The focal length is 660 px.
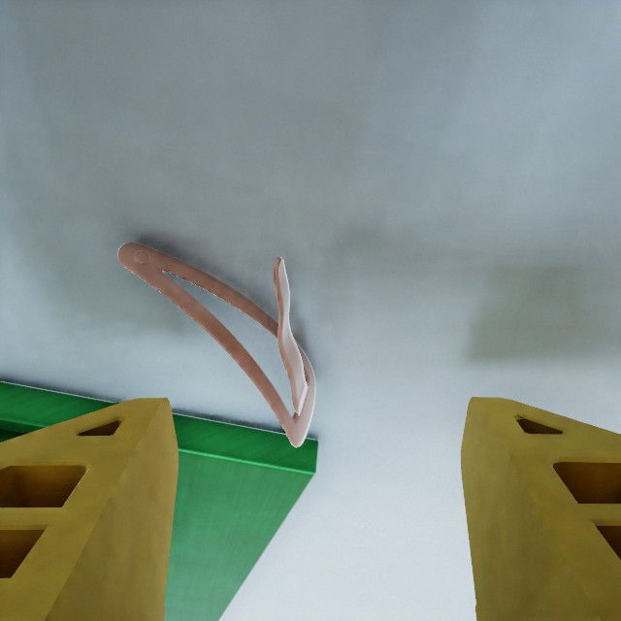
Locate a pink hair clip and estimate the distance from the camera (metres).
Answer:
(298,365), 0.101 metres

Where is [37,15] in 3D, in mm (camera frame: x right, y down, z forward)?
(-27, -29, 65)

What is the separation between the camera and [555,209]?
0.263 ft

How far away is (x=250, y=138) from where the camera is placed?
0.075 meters

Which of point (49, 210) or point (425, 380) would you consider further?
point (425, 380)

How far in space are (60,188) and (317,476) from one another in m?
0.092

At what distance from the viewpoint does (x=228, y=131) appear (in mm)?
75

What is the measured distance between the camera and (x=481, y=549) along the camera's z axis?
0.087 meters

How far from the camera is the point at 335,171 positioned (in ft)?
0.257

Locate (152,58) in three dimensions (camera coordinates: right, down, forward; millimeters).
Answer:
(-16, -26, 68)

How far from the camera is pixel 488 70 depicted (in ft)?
0.217

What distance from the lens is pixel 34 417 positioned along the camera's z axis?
0.122 meters

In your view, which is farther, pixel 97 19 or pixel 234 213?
pixel 234 213

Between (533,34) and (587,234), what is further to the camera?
(587,234)

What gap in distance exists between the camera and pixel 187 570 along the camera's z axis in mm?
192

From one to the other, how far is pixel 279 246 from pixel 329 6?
0.035 m

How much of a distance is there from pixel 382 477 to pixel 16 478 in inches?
3.61
